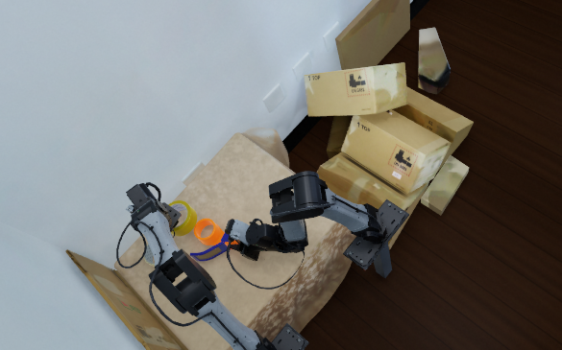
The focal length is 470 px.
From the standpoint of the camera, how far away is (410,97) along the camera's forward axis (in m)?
1.83

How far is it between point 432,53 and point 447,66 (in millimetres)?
94

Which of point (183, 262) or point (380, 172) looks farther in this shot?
point (380, 172)

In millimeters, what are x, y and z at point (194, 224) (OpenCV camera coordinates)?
(-269, 156, 1456)

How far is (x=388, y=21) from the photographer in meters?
2.00

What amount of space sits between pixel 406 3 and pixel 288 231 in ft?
4.37

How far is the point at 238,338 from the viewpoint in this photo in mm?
1106

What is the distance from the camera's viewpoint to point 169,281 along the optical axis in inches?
39.61

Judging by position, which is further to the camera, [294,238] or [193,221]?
[193,221]

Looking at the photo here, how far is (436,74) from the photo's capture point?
1.92m

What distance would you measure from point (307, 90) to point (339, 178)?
15.32 inches

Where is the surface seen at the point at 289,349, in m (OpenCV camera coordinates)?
(0.023, 0.473, 1.257)

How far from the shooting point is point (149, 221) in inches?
44.61

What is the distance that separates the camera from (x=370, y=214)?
121.5 cm

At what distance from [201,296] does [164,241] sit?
0.15m

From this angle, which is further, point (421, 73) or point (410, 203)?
point (421, 73)

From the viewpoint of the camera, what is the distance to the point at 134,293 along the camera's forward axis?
1.49m
